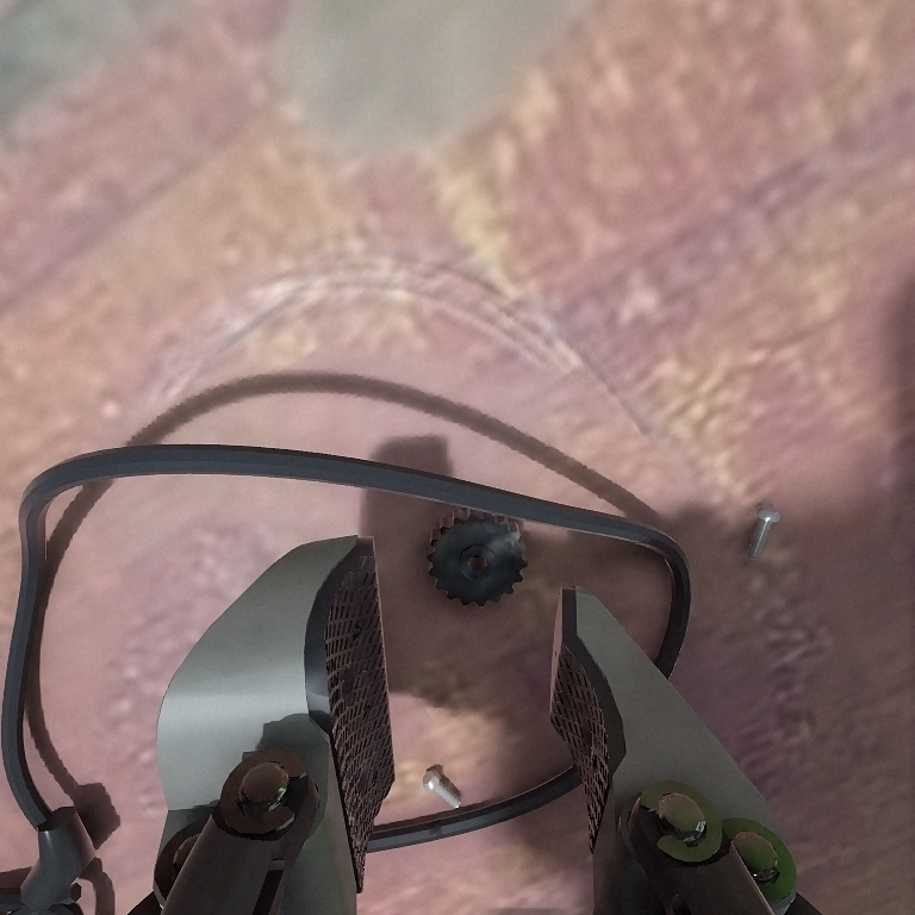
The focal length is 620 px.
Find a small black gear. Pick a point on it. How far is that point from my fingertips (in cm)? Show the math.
Where the fingertips would meet: at (469, 598), depth ≈ 12.1 cm
Small black gear: at (487, 529), depth ≈ 12.8 cm
Ahead = object depth - fingertip depth = 12.8 - 12.1 = 0.7 cm
Right of the fingertips ≈ 0.4 cm
Down from the fingertips ≈ -1.3 cm
Straight-line distance = √(ahead² + right² + down²) = √(0.7² + 0.4² + (-1.3)²) = 1.5 cm
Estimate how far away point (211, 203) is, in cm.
11.7
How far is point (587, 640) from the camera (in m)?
0.098
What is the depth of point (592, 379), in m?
0.126
